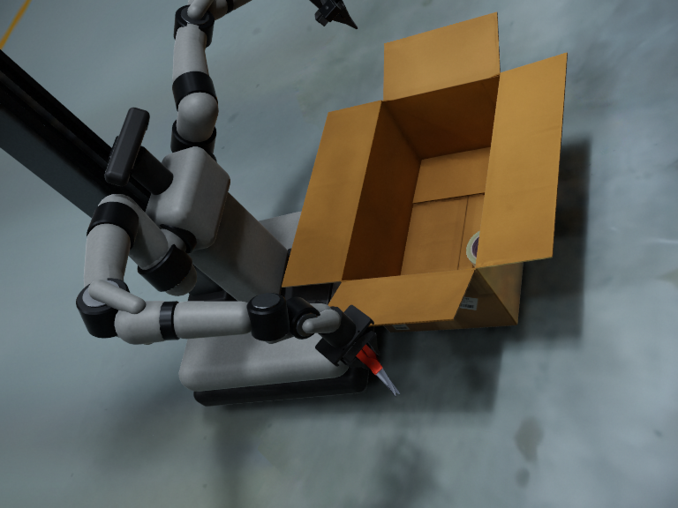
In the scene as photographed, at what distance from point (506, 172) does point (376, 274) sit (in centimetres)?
41.1

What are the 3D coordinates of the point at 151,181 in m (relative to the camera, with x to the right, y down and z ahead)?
(-0.377, -0.147, 1.567)

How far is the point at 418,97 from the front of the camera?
6.402 ft

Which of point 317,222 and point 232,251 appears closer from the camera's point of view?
point 232,251

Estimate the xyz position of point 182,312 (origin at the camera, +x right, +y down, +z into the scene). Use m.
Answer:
(-0.251, 0.094, 1.249)

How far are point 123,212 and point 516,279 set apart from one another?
87.6 centimetres

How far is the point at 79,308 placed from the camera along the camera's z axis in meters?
1.282

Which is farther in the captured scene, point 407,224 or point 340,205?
point 407,224

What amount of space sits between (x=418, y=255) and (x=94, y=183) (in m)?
0.827

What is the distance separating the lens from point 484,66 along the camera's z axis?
185.9 centimetres

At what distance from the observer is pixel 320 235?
6.027 feet

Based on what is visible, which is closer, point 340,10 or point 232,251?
point 232,251

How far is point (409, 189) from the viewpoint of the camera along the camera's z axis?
2.080 m

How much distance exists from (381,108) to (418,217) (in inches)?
11.82

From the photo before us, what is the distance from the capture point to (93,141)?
1.569 metres

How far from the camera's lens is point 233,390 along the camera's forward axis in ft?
6.302

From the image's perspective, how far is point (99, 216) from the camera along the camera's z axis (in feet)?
4.758
